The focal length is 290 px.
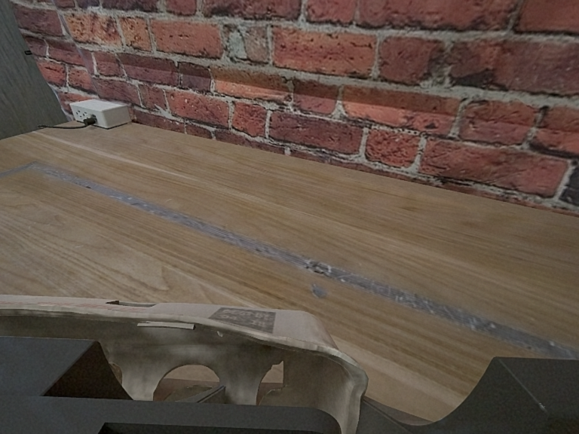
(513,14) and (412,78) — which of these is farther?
(412,78)

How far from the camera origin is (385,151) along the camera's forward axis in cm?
50.9

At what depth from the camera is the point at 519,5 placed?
1.157ft

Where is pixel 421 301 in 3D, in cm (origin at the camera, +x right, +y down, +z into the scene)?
(13.3, 8.6, 29.4)

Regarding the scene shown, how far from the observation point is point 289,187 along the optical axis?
486mm

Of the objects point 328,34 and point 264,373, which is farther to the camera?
point 328,34

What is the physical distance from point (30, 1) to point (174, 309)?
107.0cm

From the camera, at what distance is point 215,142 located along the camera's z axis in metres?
0.657

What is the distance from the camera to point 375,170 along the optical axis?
1.739ft

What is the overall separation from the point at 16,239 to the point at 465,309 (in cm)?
53.8

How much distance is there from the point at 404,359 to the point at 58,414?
262mm

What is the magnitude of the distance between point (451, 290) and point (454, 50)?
1.072ft

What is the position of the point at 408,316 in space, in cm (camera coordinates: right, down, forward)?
(11.5, 9.6, 28.0)

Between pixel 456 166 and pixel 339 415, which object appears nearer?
pixel 339 415

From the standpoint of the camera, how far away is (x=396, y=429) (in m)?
0.084

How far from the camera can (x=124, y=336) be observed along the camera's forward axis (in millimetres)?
145

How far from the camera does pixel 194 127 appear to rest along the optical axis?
702 millimetres
